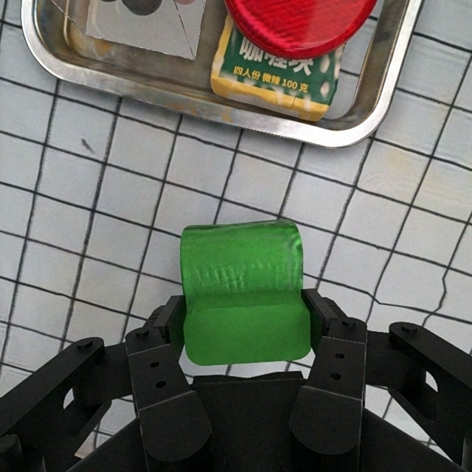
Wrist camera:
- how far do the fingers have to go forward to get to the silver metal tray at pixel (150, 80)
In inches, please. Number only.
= 3.1
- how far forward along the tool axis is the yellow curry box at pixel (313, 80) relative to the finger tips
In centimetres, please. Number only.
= 5.9
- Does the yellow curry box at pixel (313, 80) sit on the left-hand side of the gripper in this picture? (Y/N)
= N
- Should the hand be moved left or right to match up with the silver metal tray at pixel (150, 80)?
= left
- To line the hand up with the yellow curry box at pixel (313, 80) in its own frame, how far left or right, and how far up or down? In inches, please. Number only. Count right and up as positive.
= [1.8, 5.2]
